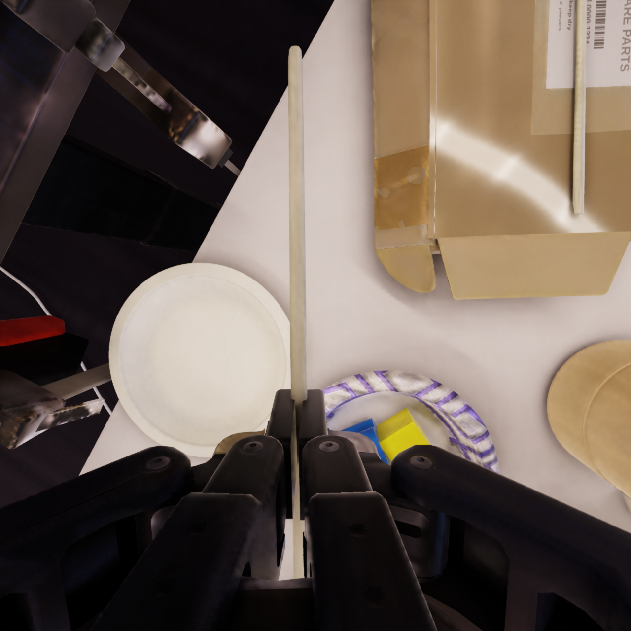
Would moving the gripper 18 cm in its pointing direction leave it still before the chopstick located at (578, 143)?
no

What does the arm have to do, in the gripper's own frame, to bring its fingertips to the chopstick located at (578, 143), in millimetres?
155 to the right, 116 up, 105 forward

